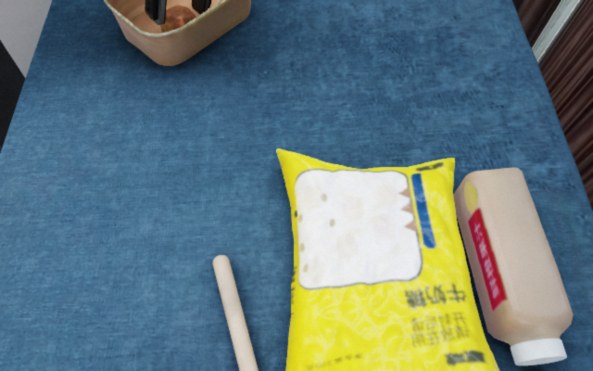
How far from the camera would you say the wooden drumstick near (247, 358) is? Roughly is fine. Reply in plain English.
Answer: From the viewpoint of this photo, the wooden drumstick near (247, 358) is 0.38m away.
How far from the camera would you say the beige drink bottle near (526, 259) is? Roughly is fine. Reply in plain English.
Answer: In camera coordinates, the beige drink bottle near (526, 259) has a depth of 0.39m.
Is the point at (536, 187) more remote from the camera than the point at (421, 57)?
Answer: Nope
Is the point at (378, 347) farther from the camera than the point at (397, 123)?
Answer: Nope
What distance separates the beige drink bottle near (526, 259) from the wooden drumstick near (247, 358)? Roughly is fine. Reply in plain English.
Answer: The distance from the beige drink bottle near (526, 259) to the wooden drumstick near (247, 358) is 0.24m.
Find the depth of the point at (211, 27). Roughly is fine. Reply in plain English.
Answer: The point at (211, 27) has a depth from the camera of 0.55m.
Could you estimate how far the point at (86, 118) is from the camera? Roughly is fine. Reply in plain English.
Answer: The point at (86, 118) appears at a camera distance of 0.51m.
